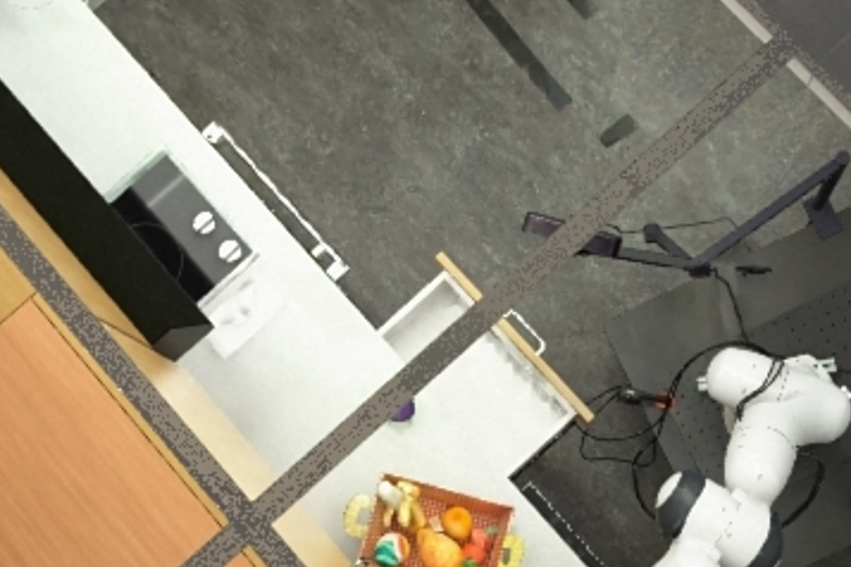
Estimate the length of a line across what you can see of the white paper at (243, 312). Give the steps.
Real size ≈ 17.3 cm
Edge pixels: (209, 347), (271, 285)
Apparent size = sqrt((271 - 209)^2 + (347 - 285)^2) = 88 px
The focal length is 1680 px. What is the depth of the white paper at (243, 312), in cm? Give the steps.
Depth = focal length * real size / apparent size = 1680 * 17.3 / 88 = 330.3 cm
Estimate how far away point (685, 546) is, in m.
2.670
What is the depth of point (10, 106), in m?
2.791
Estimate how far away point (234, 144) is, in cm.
371.7
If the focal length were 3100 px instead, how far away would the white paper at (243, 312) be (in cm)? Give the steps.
Depth = focal length * real size / apparent size = 3100 * 17.3 / 88 = 609.4 cm
